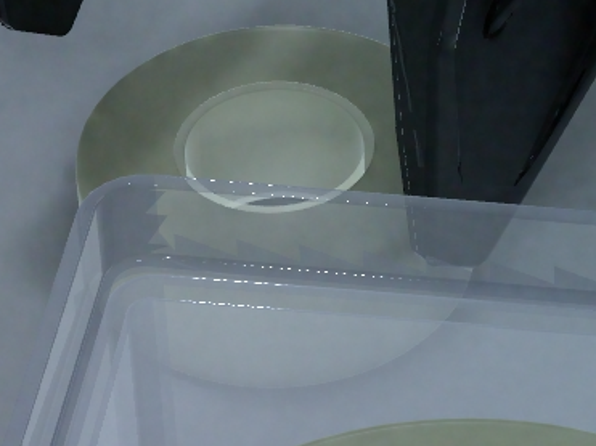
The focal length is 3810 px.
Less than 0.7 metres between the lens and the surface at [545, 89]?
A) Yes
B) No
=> A
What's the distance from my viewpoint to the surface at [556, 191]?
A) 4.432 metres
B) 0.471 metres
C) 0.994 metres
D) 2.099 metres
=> B
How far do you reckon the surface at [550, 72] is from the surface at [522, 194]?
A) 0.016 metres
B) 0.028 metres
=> A
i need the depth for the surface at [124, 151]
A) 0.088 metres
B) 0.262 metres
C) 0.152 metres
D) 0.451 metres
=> D
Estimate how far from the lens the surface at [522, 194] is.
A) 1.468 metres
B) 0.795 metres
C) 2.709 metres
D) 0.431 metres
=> D
